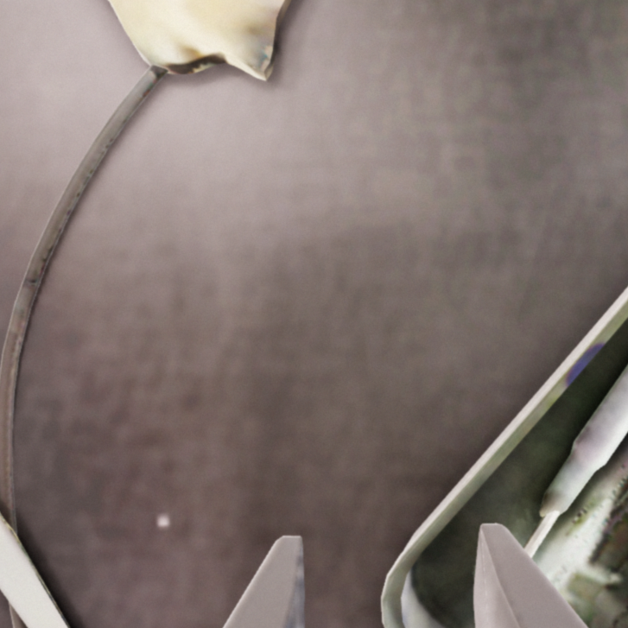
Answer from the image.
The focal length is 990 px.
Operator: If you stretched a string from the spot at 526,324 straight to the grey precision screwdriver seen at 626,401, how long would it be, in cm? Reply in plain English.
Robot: The straight-line distance between the spot at 526,324 and the grey precision screwdriver seen at 626,401 is 2.8 centimetres.
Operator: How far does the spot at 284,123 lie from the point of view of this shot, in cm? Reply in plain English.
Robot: The estimated depth of the spot at 284,123 from the camera is 22.6 centimetres.
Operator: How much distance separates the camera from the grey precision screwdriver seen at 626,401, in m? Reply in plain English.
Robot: The grey precision screwdriver seen at 626,401 is at a depth of 0.202 metres.
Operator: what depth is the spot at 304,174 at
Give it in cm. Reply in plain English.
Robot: The estimated depth of the spot at 304,174 from the camera is 22.4 centimetres.
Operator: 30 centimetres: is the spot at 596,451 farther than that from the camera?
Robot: no
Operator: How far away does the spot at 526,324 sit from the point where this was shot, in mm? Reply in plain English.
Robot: The spot at 526,324 lies at roughly 217 millimetres from the camera.
